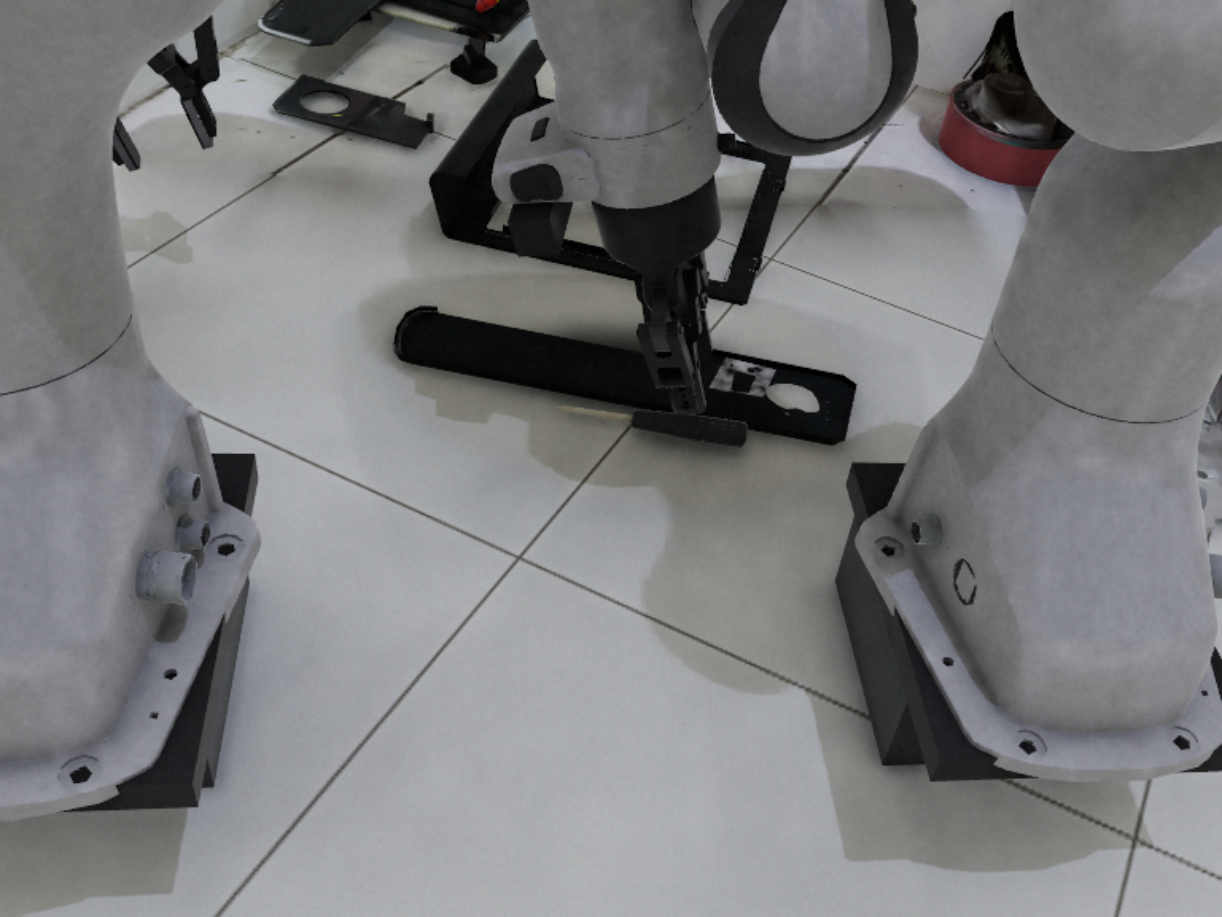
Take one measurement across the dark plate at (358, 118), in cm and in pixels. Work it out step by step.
Real span ≈ 14.4 cm
Edge pixels: (285, 92), (434, 131)
Apparent span = sqrt((434 - 285)^2 + (131 - 92)^2) = 154 px
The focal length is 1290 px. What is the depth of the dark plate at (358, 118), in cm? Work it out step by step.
Distance from the camera = focal length * real span / apparent span = 1290 * 14.4 / 154 = 120.6 cm
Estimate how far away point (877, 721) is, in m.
0.745
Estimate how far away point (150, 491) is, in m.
0.561
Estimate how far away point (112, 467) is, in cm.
54.3
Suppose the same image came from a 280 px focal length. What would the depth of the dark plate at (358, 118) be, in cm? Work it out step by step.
Distance from the camera = focal length * real span / apparent span = 280 * 14.4 / 154 = 26.2 cm
